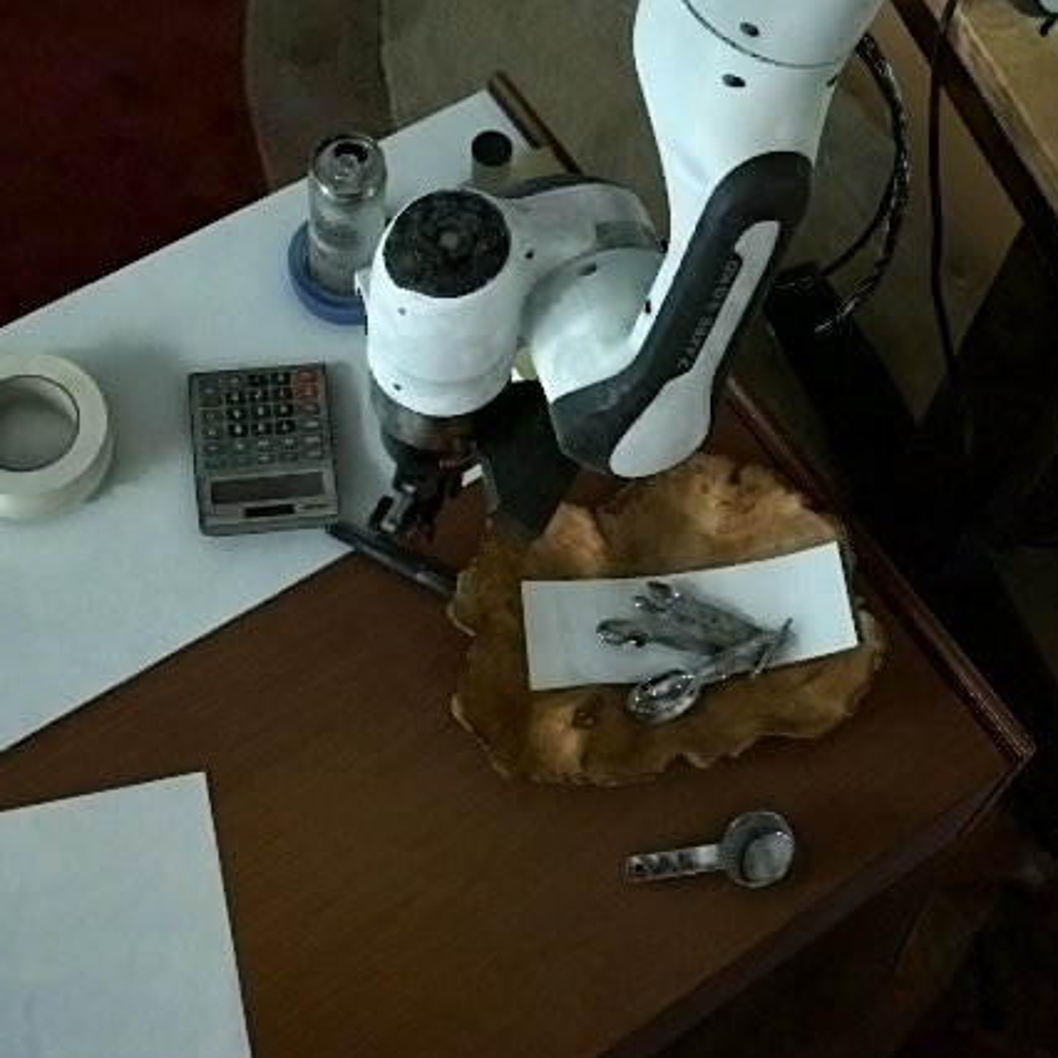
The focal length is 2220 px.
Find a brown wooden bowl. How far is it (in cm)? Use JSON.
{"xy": [584, 731], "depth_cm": 153.3}
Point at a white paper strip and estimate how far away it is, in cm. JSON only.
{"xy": [818, 622], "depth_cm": 161.5}
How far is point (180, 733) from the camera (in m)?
1.54
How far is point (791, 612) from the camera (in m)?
1.62
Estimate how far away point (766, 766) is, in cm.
158.9
